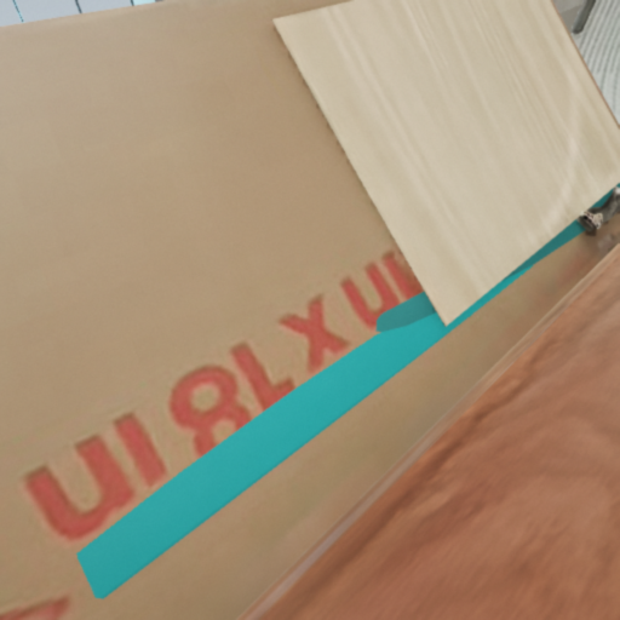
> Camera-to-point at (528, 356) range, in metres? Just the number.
0.155
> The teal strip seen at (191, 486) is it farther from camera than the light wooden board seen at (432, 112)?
No.
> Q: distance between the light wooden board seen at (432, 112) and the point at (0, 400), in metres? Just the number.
0.218
